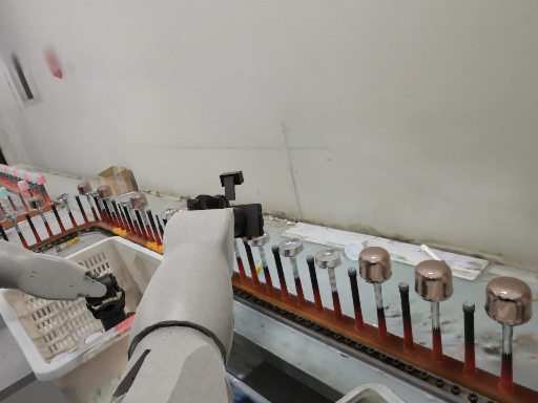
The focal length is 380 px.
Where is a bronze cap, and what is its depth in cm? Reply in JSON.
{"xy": [376, 261], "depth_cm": 63.4}
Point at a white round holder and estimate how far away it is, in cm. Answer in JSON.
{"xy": [352, 249], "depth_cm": 105.5}
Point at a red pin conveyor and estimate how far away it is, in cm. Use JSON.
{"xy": [422, 360], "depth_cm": 65.2}
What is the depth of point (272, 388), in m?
0.91
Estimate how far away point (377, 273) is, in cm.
63.9
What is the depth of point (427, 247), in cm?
99.8
